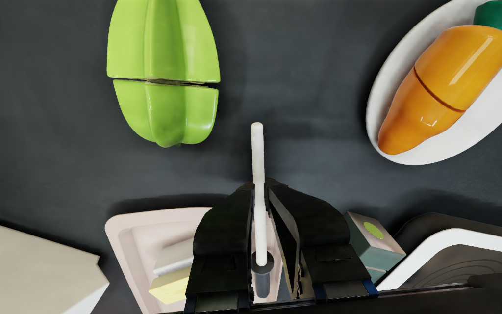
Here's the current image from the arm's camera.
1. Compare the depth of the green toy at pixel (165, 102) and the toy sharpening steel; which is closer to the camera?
Closer: the green toy
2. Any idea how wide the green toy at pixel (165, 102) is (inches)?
It measures about 1.1 inches.
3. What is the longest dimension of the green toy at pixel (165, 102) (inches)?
close to 1.8 inches
